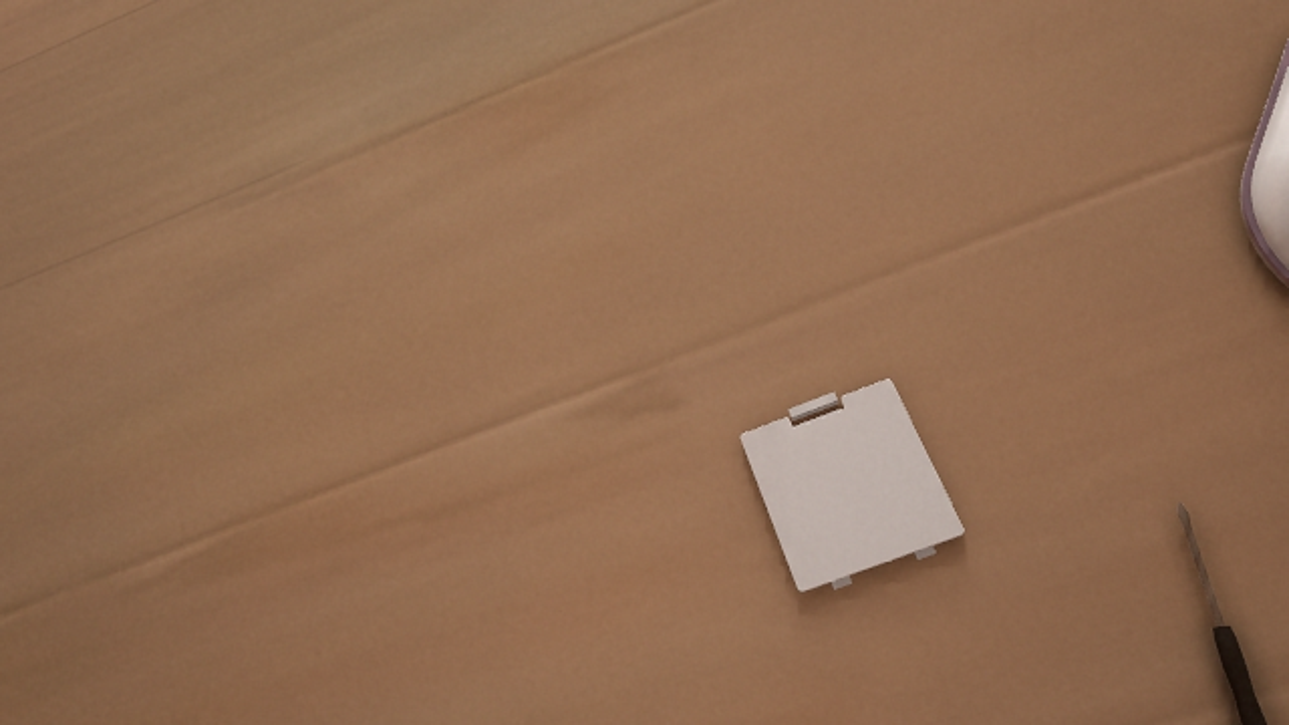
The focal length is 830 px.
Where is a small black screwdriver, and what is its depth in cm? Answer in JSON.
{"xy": [1225, 643], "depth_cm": 24.4}
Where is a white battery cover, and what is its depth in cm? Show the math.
Position in the image: (875, 470)
Edge pixels: (819, 399), (882, 563)
Span in pixels = √((882 - 819)² + (563 - 399)²) = 176 px
Physical span ≈ 6.2 cm
Distance = focal length × physical span / span in pixels = 830 × 6.2 / 176 = 29.2 cm
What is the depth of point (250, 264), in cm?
40.7
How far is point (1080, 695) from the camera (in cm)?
25.3
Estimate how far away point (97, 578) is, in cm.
35.8
